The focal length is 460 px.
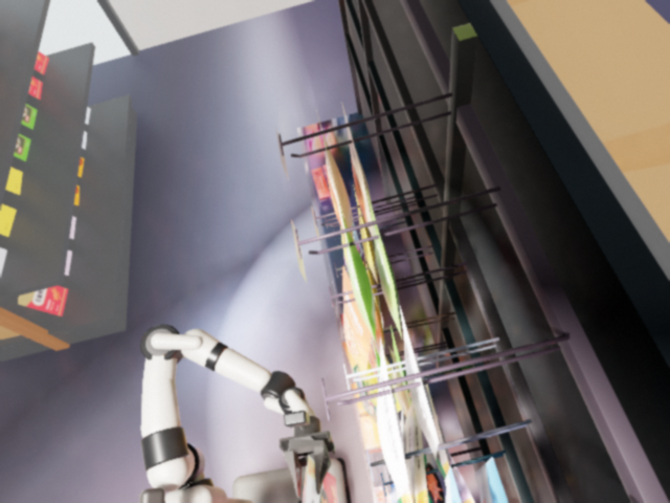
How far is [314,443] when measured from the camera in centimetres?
89.5

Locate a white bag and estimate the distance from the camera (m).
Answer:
[396, 440], 0.569 m

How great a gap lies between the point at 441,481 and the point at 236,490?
3.823 ft

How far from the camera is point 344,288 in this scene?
3.438 ft

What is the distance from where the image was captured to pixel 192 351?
3.440 feet

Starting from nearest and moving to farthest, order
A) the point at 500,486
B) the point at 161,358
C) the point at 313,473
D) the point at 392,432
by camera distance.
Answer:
the point at 500,486 < the point at 392,432 < the point at 313,473 < the point at 161,358

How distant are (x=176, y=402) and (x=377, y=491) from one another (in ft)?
3.74

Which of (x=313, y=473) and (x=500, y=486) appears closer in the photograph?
(x=500, y=486)

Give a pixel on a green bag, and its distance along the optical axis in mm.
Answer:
(359, 278), 672 mm

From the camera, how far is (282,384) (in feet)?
3.38

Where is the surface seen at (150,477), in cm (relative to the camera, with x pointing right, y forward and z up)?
(-36.8, 92.5, -45.0)

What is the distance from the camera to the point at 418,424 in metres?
0.83

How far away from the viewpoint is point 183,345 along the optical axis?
1032 millimetres

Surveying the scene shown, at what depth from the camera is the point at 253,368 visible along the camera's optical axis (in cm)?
104.6

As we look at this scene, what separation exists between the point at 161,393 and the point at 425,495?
57.8 centimetres

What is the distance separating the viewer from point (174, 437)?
0.96 meters

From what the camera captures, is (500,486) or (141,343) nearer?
(500,486)

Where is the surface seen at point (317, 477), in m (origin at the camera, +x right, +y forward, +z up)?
(-0.032, 0.860, -0.418)

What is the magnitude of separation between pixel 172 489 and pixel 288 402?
28.2 centimetres

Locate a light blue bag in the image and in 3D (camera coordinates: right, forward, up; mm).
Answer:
[450,493], at (137, 551, -286)
